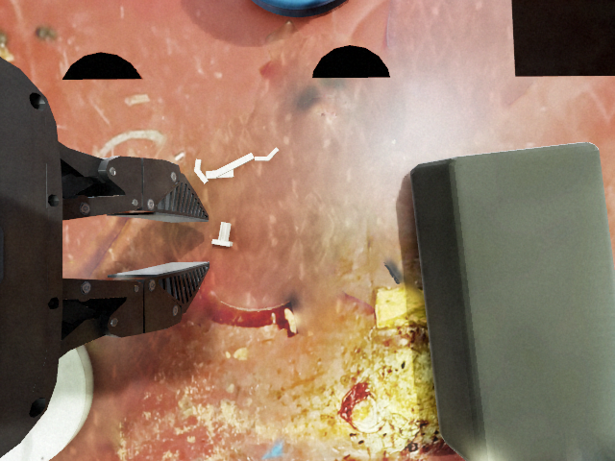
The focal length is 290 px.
From the lens, the white scrap at x=244, y=158 is about 23.8 cm away.
The real-world distance between the white scrap at x=244, y=158 and the spot at pixel x=275, y=132 is approximately 3.4 cm.
Relative to the camera, the spot at pixel x=92, y=312 sits at a depth of 10.6 cm.
The camera's distance to the spot at pixel x=432, y=374 comes out to 22.6 cm.
Between the spot at pixel x=44, y=344 and the spot at pixel x=205, y=3, the one lying at greater depth is the spot at pixel x=205, y=3.
The camera sees the spot at pixel x=86, y=7 at a depth of 24.7 cm.
